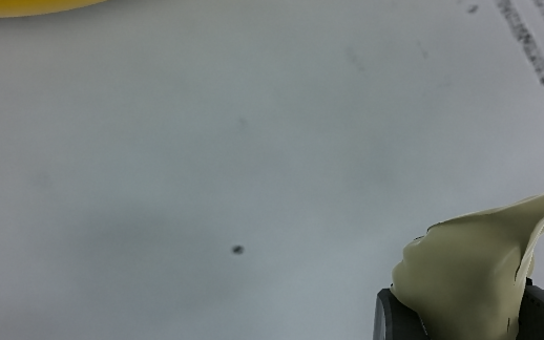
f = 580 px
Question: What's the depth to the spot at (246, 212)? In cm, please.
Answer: Approx. 16.1 cm.

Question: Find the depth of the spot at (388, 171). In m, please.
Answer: Approx. 0.163 m.

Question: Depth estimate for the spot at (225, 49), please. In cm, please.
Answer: Approx. 15.8 cm.

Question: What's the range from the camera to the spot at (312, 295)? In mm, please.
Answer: Approx. 163 mm.

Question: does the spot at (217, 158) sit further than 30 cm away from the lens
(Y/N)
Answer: N.

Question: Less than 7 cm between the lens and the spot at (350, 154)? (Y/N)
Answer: N.

